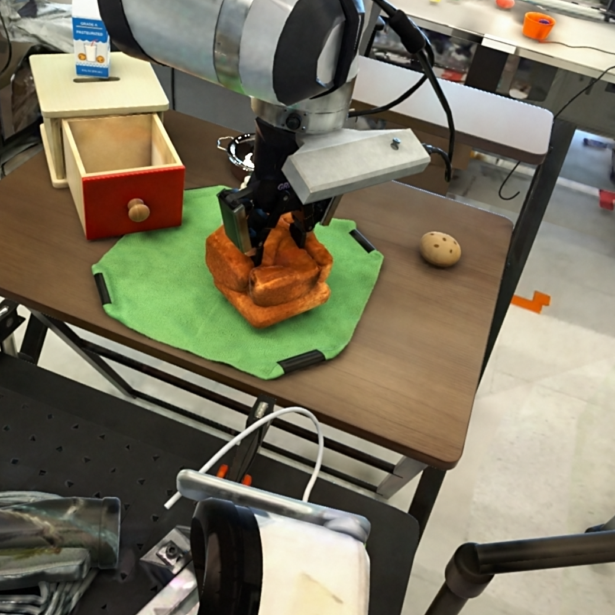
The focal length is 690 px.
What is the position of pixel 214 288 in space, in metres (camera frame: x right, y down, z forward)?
(-0.105, -0.022, 0.773)

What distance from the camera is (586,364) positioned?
71.52 inches

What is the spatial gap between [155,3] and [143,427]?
356 millimetres

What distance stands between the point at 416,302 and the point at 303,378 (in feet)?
0.626

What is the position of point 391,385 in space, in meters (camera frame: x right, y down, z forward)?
(0.086, 0.080, 0.711)

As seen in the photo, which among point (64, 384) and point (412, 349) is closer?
point (64, 384)

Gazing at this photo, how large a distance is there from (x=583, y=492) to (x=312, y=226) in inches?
44.00

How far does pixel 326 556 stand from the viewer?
14.93 inches

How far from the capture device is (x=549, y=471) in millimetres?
1551

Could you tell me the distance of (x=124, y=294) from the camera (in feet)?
2.439

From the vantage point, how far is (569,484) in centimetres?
153.3

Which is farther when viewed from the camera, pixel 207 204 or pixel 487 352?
pixel 487 352

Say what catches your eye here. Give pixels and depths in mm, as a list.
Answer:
- spotted potato (436, 245): 851 mm
- headset (263, 565): 367 mm

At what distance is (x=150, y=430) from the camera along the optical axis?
0.619 m

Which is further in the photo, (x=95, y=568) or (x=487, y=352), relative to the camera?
(x=487, y=352)

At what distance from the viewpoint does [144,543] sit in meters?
0.532

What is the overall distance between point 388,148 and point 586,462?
124.5cm

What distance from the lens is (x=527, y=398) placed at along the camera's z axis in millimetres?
1697
